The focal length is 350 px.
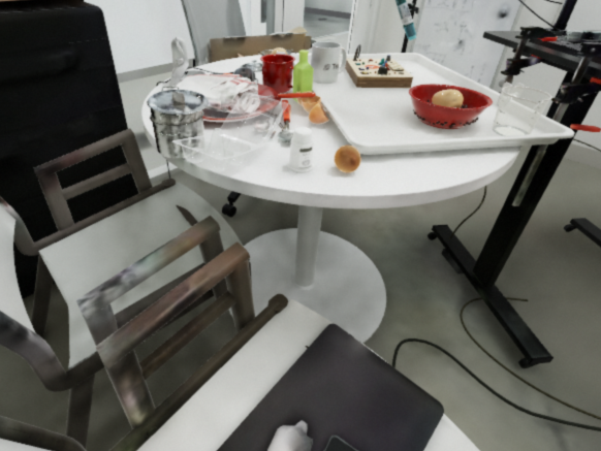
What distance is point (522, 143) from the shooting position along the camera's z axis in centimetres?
71.8

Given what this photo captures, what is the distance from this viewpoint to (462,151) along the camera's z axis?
697mm

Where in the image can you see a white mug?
[322,62]

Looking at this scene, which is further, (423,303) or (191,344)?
(423,303)

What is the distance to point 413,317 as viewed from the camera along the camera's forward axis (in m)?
1.306

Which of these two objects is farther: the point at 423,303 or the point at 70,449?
the point at 423,303

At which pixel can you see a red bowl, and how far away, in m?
(423,93), 0.818 m

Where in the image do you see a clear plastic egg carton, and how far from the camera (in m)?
[241,140], 0.619 m

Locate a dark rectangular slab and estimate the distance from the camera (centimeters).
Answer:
(361, 388), 65.8 centimeters

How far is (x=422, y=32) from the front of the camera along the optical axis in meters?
2.409

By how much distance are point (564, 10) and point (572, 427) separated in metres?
1.159

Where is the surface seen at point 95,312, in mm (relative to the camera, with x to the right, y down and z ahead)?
(-340, 136, 561)

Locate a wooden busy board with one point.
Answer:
(391, 73)

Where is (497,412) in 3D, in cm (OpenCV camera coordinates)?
(51.8, 49.2, 109.7)

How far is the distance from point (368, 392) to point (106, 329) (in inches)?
18.17

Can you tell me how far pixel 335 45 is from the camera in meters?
0.953

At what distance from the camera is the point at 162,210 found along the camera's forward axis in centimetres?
101.3

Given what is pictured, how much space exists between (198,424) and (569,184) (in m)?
2.235

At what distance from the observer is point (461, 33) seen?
2.258 m

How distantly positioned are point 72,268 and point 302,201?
68.5 cm

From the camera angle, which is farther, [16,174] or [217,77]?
[16,174]

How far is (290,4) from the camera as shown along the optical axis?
6.253 feet
